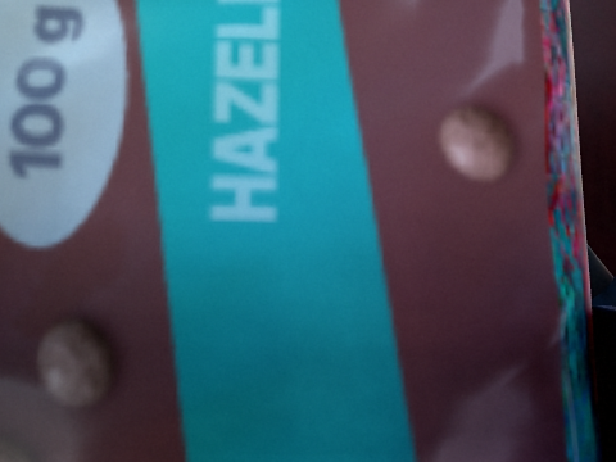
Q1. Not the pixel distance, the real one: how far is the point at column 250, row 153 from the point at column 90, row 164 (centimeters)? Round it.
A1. approx. 2 cm

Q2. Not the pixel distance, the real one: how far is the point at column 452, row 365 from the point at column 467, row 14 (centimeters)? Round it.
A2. approx. 4 cm

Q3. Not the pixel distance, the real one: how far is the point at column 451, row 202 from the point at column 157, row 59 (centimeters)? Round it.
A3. approx. 4 cm

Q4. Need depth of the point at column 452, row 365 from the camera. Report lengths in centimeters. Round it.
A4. approx. 7 cm

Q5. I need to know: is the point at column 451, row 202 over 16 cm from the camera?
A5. no

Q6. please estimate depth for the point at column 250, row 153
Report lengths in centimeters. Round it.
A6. approx. 8 cm

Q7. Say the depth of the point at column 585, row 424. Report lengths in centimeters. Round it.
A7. approx. 7 cm

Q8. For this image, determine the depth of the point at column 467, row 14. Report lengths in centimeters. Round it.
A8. approx. 8 cm

